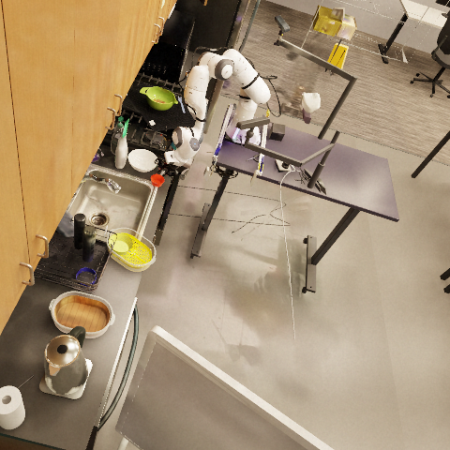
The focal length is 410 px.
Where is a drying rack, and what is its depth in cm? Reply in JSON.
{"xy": [71, 251], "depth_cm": 197.0}
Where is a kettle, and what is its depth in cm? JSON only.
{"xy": [67, 357], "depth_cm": 142.9}
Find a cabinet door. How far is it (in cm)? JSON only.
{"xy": [88, 77], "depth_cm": 129.7}
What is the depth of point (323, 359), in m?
2.912
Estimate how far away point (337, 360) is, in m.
2.931
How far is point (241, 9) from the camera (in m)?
3.186
